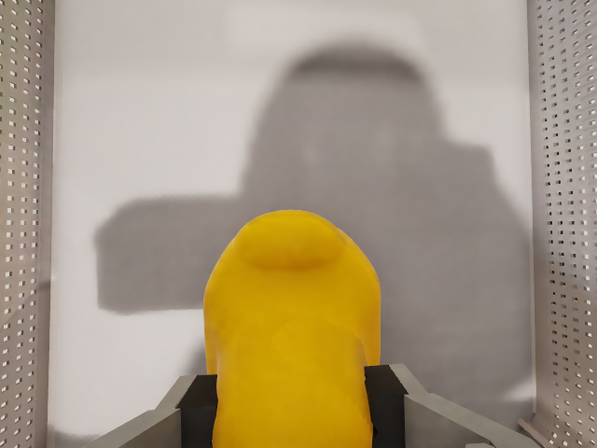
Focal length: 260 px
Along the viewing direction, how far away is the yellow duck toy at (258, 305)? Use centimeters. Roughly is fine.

8 centimeters, roughly.

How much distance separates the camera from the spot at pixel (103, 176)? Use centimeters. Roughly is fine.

Roughly 14 centimeters.

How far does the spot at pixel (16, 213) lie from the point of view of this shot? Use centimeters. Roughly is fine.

Estimated at 12 centimeters.

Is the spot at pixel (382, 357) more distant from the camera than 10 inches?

No

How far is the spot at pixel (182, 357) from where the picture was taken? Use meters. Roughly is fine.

Depth: 0.13 meters.

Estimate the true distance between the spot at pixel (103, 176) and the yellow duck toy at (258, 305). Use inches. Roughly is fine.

It's about 4 inches.

